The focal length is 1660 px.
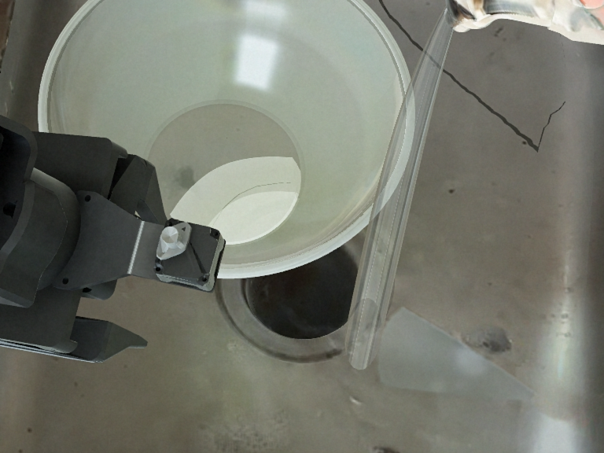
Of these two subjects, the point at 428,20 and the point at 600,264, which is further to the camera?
the point at 428,20

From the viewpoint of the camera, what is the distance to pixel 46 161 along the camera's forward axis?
2.616ft

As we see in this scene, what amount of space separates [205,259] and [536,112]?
0.486 metres

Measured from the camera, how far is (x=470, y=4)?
2.440ft

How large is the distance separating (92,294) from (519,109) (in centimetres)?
46.7

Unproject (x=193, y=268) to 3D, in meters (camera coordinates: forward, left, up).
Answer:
(0.728, 0.047, -0.018)

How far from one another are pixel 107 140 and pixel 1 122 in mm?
69

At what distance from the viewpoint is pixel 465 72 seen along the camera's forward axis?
1171mm

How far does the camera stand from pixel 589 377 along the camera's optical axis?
106.2 cm

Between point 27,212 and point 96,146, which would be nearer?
point 27,212

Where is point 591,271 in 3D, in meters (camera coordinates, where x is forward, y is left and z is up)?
(1.098, -0.191, -0.030)

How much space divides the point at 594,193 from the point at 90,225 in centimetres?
46.3

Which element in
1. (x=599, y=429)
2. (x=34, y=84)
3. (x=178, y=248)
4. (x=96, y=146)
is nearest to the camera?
(x=178, y=248)

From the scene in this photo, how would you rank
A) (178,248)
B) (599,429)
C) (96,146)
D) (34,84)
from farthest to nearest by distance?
(34,84) > (599,429) > (96,146) > (178,248)

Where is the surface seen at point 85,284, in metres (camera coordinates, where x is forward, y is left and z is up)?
(0.761, 0.099, -0.026)

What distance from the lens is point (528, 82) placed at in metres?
1.169

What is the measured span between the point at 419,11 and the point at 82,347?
0.490m

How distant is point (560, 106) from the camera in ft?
3.810

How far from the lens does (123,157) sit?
0.791 meters

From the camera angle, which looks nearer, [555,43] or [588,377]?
[588,377]

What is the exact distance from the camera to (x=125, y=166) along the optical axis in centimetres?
79.5

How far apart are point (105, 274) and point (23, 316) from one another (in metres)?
0.050

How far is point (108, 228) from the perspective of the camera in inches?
30.06
